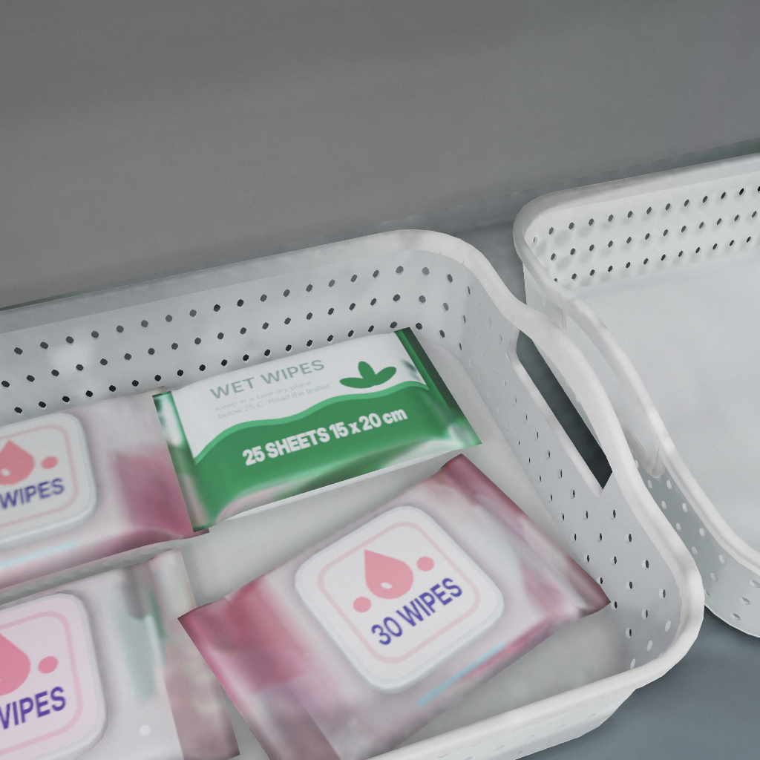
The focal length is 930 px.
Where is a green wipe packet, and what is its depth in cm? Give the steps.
Location: (311, 424)
Endpoints: (173, 463), (442, 380)
Apparent span = sqrt((442 - 173)**2 + (463 - 380)**2) = 282 px
True span ~ 14.1 cm
Depth = focal length * true span / apparent span = 930 * 14.1 / 282 = 46.5 cm
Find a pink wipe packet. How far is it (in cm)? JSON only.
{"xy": [65, 507], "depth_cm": 40.3}
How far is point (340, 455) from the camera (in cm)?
43.0
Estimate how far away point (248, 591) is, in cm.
38.0
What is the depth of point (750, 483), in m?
0.445
